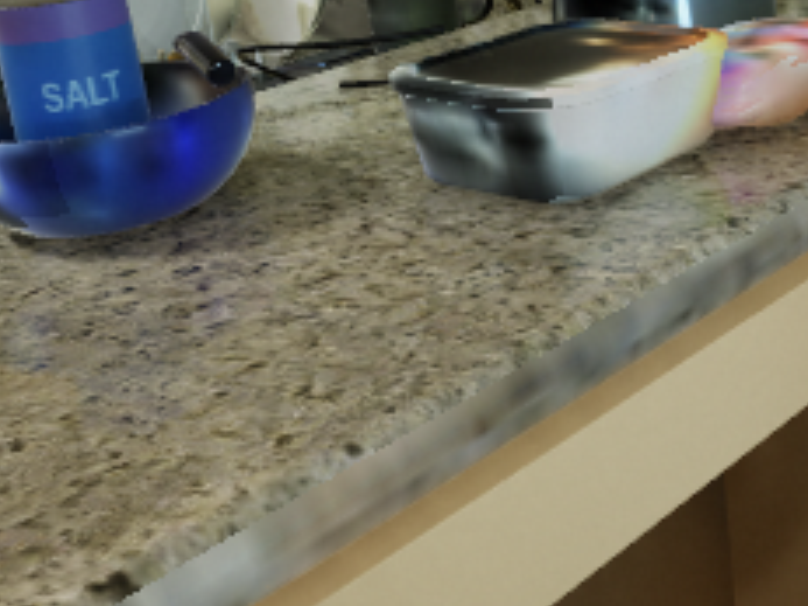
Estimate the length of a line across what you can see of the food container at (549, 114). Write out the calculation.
True size: about 17.0 cm
Endpoints: (420, 152), (720, 66)
Size in the image = sqrt((720 - 420)^2 + (152 - 66)^2) = 312 px
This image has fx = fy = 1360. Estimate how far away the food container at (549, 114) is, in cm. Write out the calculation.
Distance = focal length * true size / size in the image = 1360 * 17.0 / 312 = 74.1 cm
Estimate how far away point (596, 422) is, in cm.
55.6
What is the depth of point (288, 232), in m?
0.700
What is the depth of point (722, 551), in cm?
143.7
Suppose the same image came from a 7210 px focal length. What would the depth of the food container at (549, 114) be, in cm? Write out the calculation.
Distance = focal length * true size / size in the image = 7210 * 17.0 / 312 = 392.9 cm
